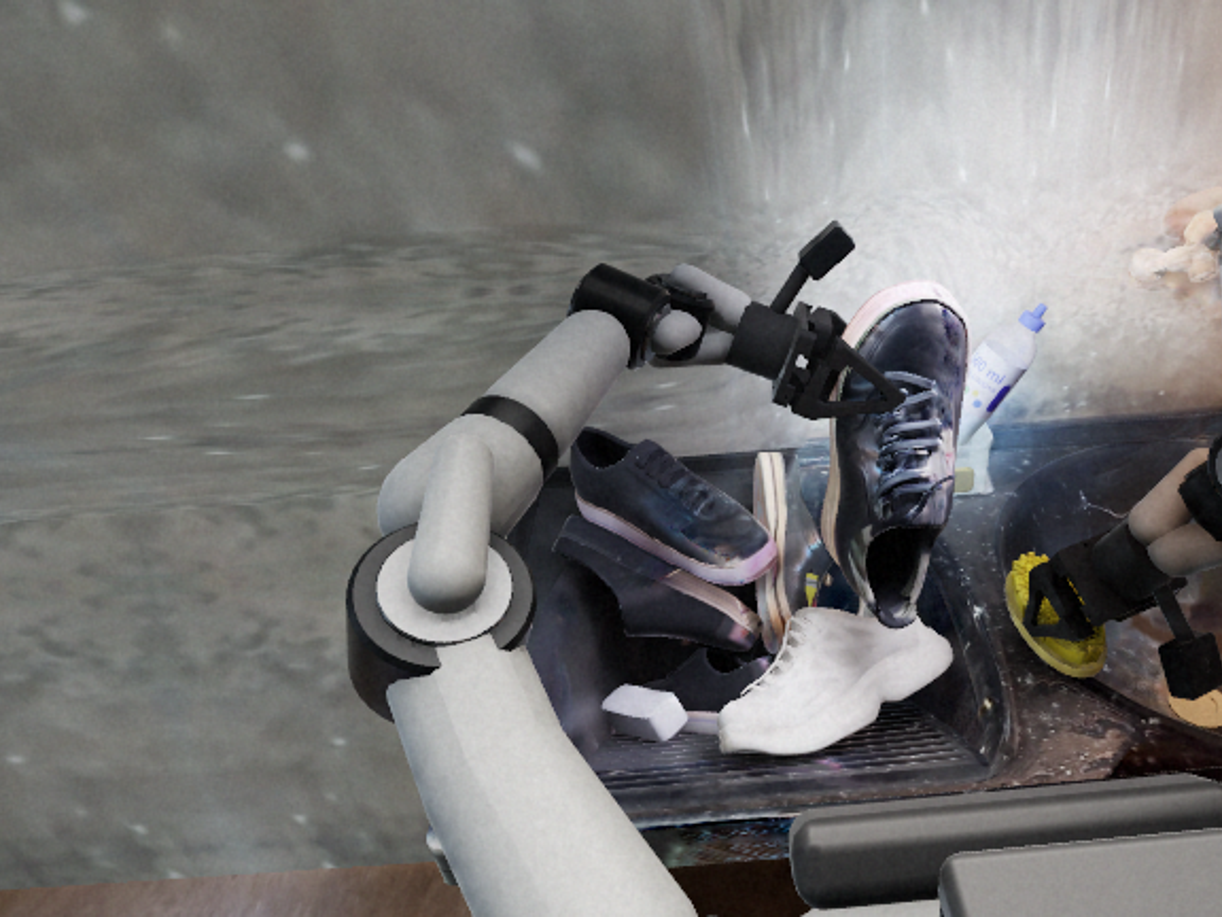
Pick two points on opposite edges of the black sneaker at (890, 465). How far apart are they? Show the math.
Real span ≈ 28.6 cm
Endpoints: (871, 611), (915, 280)
Span in the image = √((915 − 871)² + (611 − 280)²) = 334 px
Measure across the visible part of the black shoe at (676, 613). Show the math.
Real span ≈ 24.0 cm
Endpoints: (551, 548), (746, 650)
Span in the image = √((746 − 551)² + (650 − 548)²) = 220 px
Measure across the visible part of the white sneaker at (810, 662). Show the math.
Real span ≈ 12.6 cm
Endpoints: (784, 624), (857, 730)
Span in the image = √((857 − 784)² + (730 − 624)²) = 129 px
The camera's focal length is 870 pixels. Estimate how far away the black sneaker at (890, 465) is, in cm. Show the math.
Depth = focal length × real span / span in the image = 870 × 28.6 / 334 = 74.5 cm
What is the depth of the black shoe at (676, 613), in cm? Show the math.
Depth = focal length × real span / span in the image = 870 × 24.0 / 220 = 94.9 cm
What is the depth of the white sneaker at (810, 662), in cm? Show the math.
Depth = focal length × real span / span in the image = 870 × 12.6 / 129 = 85.0 cm
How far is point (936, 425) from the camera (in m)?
0.704
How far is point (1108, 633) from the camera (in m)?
1.075
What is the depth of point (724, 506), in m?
0.948
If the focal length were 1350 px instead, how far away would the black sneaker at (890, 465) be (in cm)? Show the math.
Depth = focal length × real span / span in the image = 1350 × 28.6 / 334 = 115.6 cm
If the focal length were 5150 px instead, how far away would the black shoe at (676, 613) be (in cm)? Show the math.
Depth = focal length × real span / span in the image = 5150 × 24.0 / 220 = 561.8 cm
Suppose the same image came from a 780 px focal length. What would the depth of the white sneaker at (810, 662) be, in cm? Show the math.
Depth = focal length × real span / span in the image = 780 × 12.6 / 129 = 76.2 cm
